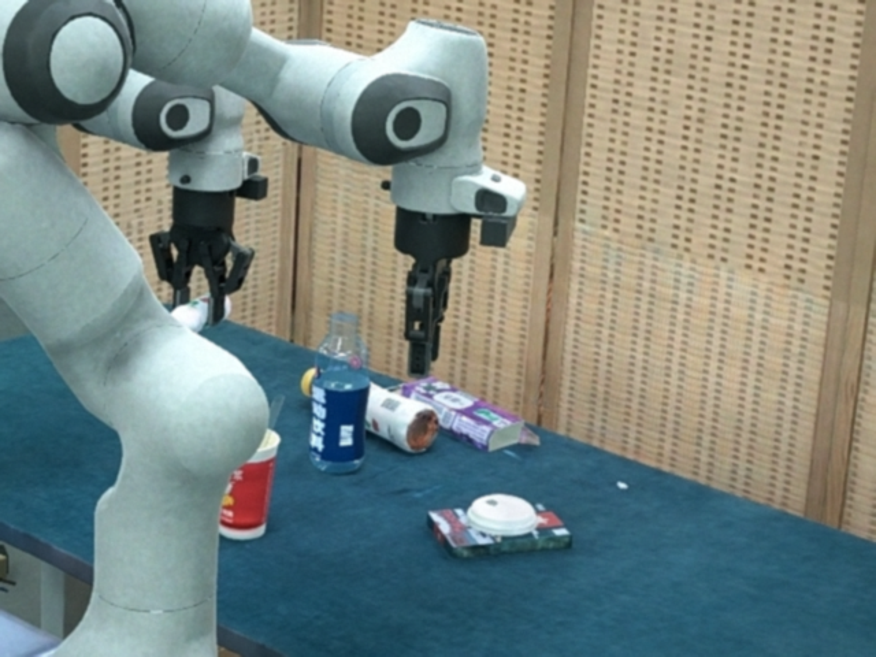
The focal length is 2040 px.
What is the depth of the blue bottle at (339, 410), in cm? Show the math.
Physical size ≈ 20.1 cm
Opposite edges: (338, 473), (342, 312)
Size in pixels = √((342 - 338)² + (473 - 312)²) = 161 px
Depth = focal length × physical size / size in pixels = 2040 × 20.1 / 161 = 254.7 cm
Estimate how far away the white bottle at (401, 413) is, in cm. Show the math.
Physical size ≈ 5.9 cm
Opposite edges: (391, 441), (408, 398)
Size in pixels = √((408 - 391)² + (441 - 398)²) = 46 px
Depth = focal length × physical size / size in pixels = 2040 × 5.9 / 46 = 261.7 cm
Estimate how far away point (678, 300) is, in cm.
295.1
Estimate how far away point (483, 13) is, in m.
3.069
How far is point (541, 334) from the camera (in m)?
3.117
